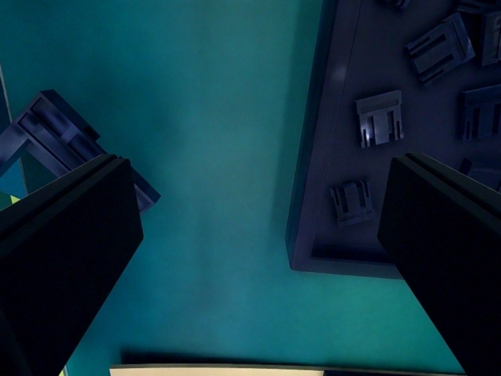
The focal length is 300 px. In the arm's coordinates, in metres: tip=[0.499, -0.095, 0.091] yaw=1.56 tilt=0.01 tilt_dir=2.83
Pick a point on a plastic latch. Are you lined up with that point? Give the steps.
Plastic latch: pixel (475, 115)
Spot straight below the gripper: (257, 129)
Offset right in the image ≈ 0.094 m
Offset up in the image ≈ 0.009 m
Image right, in the arm's axes = (cos(yaw), sin(yaw)) = (cos(1.56), sin(1.56)) = (0.011, 1.000)
Image up, in the arm's axes = (-sin(yaw), cos(yaw)) = (-1.000, 0.011)
Move = offset right * image right + offset up * image up = 0.094 * (0.011, 1.000) + 0.009 * (-1.000, 0.011) = (-0.008, 0.094) m
New position = tip + move = (0.499, -0.095) + (-0.008, 0.094) = (0.491, -0.001) m
Length of the move = sqrt((-0.008)^2 + 0.094^2) = 0.094 m
Lined up (within 0.02 m)? 0.094 >= 0.02, so no
